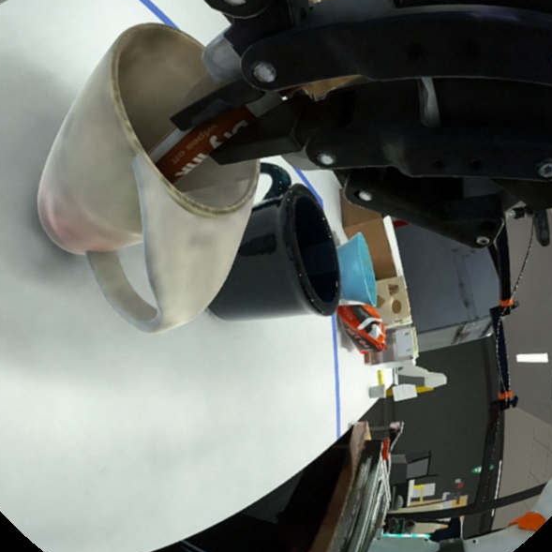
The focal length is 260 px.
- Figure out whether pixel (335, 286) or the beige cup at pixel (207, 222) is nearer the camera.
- The beige cup at pixel (207, 222).
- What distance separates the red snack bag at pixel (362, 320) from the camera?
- 50.9 centimeters.
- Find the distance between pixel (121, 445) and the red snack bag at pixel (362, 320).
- 47.7 centimeters.
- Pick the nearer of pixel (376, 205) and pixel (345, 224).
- Pixel (376, 205).
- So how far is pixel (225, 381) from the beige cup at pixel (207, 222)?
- 16.7 centimeters.
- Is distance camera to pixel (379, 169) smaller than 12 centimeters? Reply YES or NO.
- YES.
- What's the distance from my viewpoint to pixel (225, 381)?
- 20.8 centimeters.
